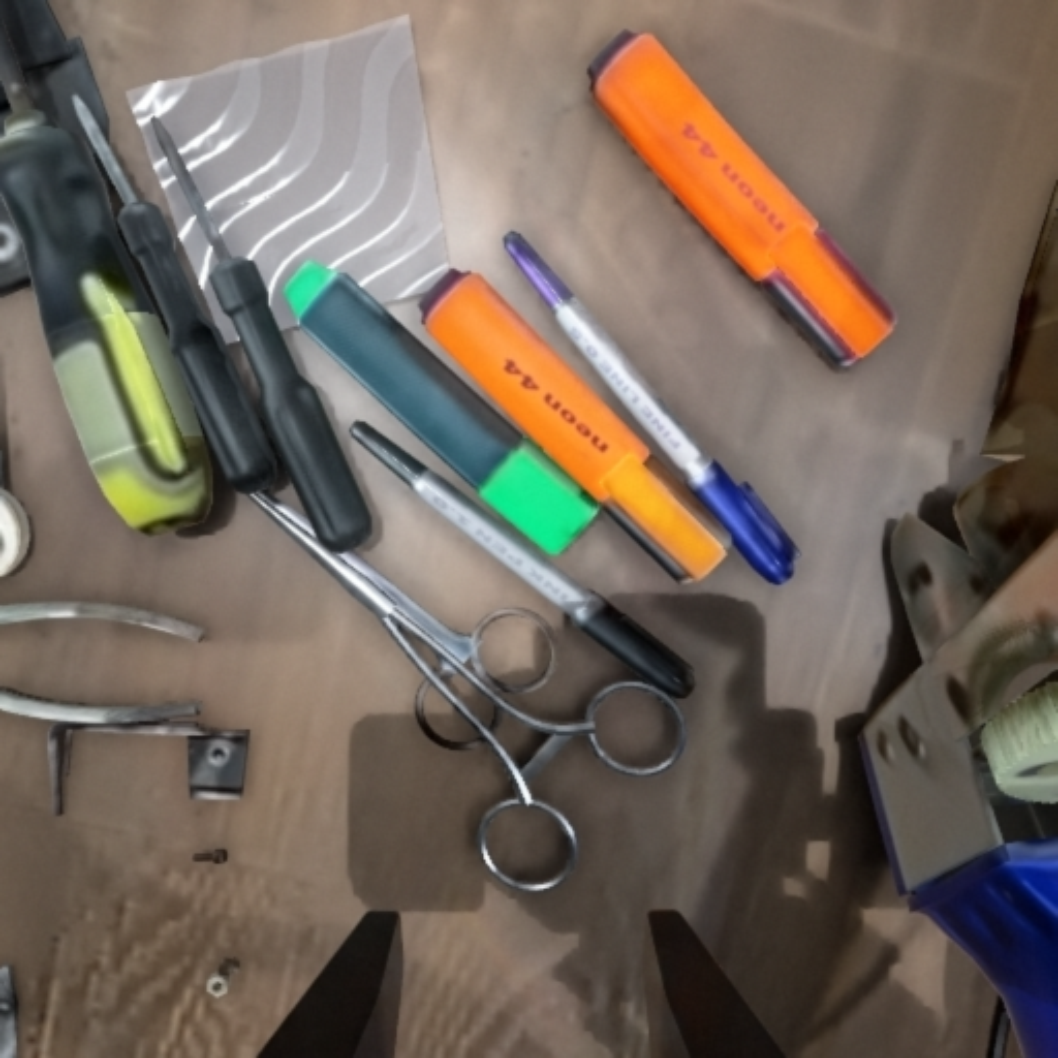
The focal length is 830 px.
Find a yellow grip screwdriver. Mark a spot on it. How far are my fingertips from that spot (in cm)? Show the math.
Where the fingertips would meet: pixel (523, 940), depth ≈ 10.7 cm
Yellow grip screwdriver: pixel (108, 348), depth ≈ 23.3 cm
Ahead = object depth - fingertip depth = 23.3 - 10.7 = 12.6 cm
Right of the fingertips ≈ -11.8 cm
Down from the fingertips ≈ -10.4 cm
Total distance = sqrt(ahead^2 + right^2 + down^2) = sqrt(12.6^2 + (-11.8)^2 + (-10.4)^2) = 20.2 cm
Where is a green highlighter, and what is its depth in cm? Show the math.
Position in the image: (542, 511)
Edges: (293, 277), (578, 533)
Size in the image = sqrt((578 - 293)^2 + (533 - 277)^2) = 383 px
True size ≈ 11.6 cm
Depth = focal length * true size / size in the image = 830 * 11.6 / 383 = 25.1 cm
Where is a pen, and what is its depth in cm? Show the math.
Position in the image: (649, 408)
Edges: (518, 233), (791, 577)
Size in the image = sqrt((791 - 518)^2 + (577 - 233)^2) = 439 px
True size ≈ 13.8 cm
Depth = focal length * true size / size in the image = 830 * 13.8 / 439 = 26.1 cm
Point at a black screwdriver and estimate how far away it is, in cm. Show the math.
Position in the image: (344, 517)
Edges: (168, 132), (353, 549)
Size in the image = sqrt((353 - 168)^2 + (549 - 132)^2) = 456 px
True size ≈ 13.7 cm
Depth = focal length * true size / size in the image = 830 * 13.7 / 456 = 24.9 cm
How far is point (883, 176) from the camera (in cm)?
26.3
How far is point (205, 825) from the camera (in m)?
0.28
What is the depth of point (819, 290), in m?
0.25
